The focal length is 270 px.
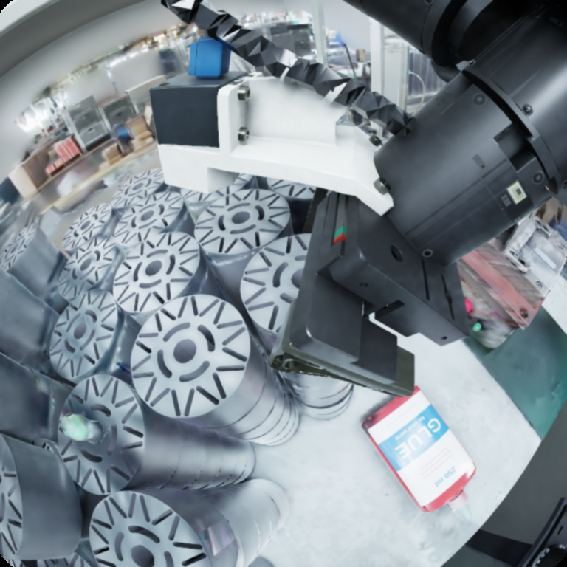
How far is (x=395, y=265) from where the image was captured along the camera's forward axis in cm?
7.4

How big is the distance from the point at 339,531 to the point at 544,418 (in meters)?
0.347

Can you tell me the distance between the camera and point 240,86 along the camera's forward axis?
7.1 centimetres

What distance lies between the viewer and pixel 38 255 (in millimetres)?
189

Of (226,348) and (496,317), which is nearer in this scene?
(226,348)

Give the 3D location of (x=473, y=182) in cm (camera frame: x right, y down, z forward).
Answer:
(5.6, -3.0, 6.3)

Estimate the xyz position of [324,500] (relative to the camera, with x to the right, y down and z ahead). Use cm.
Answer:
(5.1, 26.9, 25.6)

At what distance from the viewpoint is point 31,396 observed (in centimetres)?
11.4

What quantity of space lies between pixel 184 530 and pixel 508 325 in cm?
38.5

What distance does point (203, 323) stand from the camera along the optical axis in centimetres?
14.7

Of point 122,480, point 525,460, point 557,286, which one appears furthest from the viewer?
point 557,286

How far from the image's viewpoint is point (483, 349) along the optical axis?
0.321 m

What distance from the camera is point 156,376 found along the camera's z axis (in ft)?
0.428

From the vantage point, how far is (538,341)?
1.018 ft

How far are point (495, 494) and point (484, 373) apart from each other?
18.7cm

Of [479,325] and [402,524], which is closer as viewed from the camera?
[402,524]

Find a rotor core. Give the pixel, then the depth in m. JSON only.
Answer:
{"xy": [184, 351], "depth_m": 0.150}

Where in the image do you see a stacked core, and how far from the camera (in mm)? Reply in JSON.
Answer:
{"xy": [258, 514], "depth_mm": 150}

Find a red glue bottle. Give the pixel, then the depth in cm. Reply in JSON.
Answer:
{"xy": [432, 478], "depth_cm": 21.6}

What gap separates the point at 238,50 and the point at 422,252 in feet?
0.300
